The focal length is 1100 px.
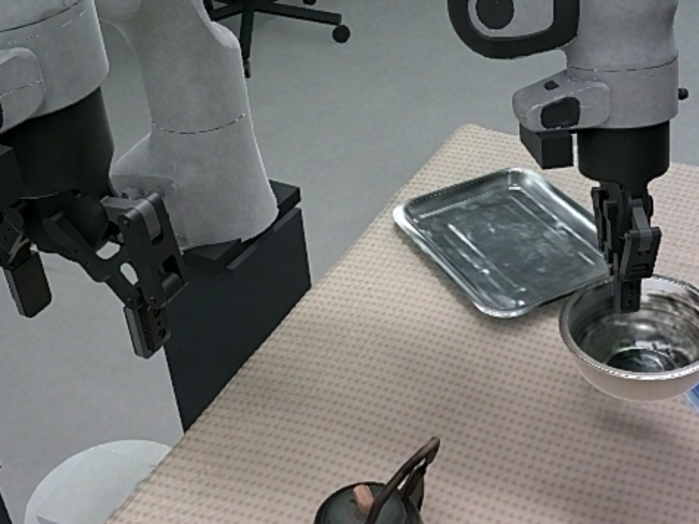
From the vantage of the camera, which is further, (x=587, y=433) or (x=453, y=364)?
(x=453, y=364)

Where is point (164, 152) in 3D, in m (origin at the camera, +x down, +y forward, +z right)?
(-0.122, 1.226, -0.206)

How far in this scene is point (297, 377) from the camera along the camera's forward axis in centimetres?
108.0

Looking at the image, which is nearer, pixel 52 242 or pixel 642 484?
pixel 52 242

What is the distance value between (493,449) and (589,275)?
0.911 feet

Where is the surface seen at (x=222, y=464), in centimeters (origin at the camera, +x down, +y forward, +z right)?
(18.1, 99.2, -11.3)

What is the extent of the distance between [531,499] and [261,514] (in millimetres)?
229

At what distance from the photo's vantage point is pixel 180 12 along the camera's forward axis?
1093 mm

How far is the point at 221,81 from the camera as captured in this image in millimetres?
1174

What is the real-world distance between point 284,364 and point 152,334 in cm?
48.3

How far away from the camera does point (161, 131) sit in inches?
47.71

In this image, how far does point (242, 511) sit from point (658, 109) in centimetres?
47.9

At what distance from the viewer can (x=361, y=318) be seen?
1.148 meters

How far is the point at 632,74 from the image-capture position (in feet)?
2.744

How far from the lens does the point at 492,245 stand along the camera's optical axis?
1233mm

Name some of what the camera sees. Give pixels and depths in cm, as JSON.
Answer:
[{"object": "steel tray", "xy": [515, 231], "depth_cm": 125.1}, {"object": "small steel bowl", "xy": [679, 348], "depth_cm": 93.5}]

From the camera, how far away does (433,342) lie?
1.105 metres

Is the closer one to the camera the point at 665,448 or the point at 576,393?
the point at 665,448
